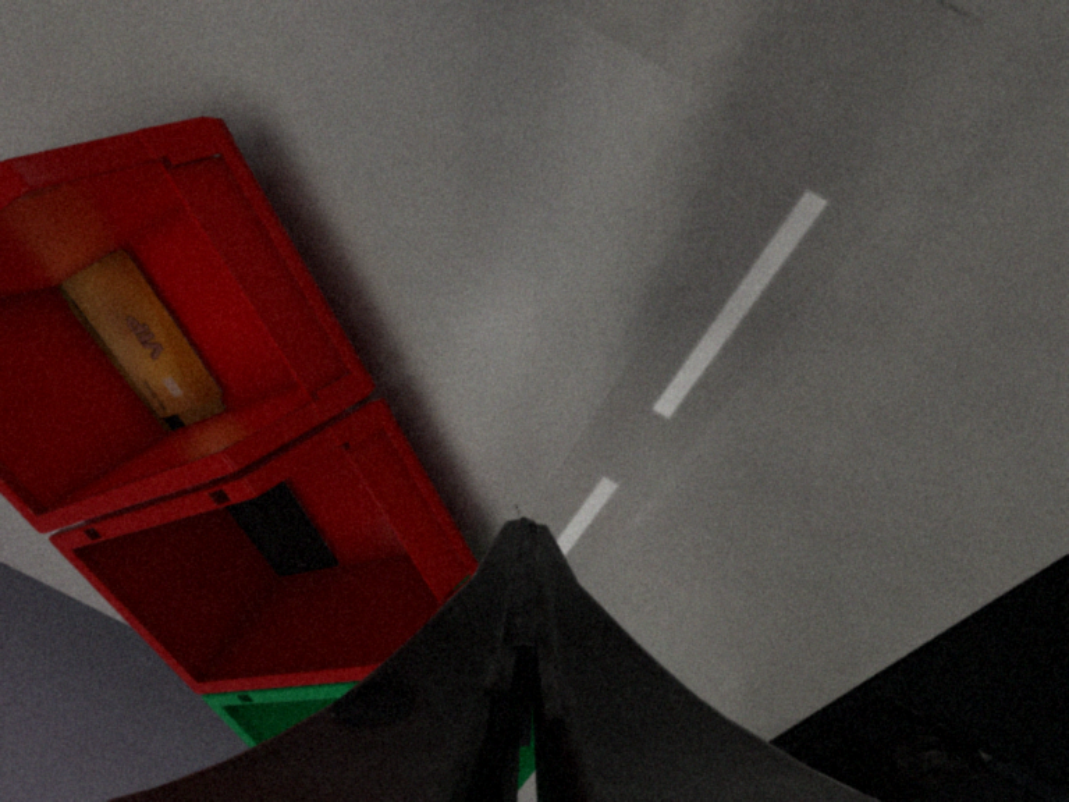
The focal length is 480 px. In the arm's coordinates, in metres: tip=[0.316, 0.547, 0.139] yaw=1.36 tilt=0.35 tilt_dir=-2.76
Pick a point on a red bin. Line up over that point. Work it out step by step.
Red bin: at (59, 391)
Where the gripper would land: (580, 355)
Offset right in the image ≈ -0.268 m
Offset up in the image ≈ -0.027 m
Image right, in the arm's axes = (cos(yaw), sin(yaw)) = (cos(1.36), sin(1.36)) = (0.209, 0.978)
Image up, in the arm's axes = (-sin(yaw), cos(yaw)) = (-0.978, 0.209)
Move = offset right × image right + offset up × image up = -0.268 × (0.209, 0.978) + (-0.027) × (-0.978, 0.209) = (-0.030, -0.268) m
New position = tip + move = (0.316, 0.547) + (-0.030, -0.268) = (0.286, 0.279) m
Distance to move = √((-0.030)² + (-0.268)²) = 0.270 m
Lined up before the move (within 0.02 m)? 0.270 ≥ 0.02, so no
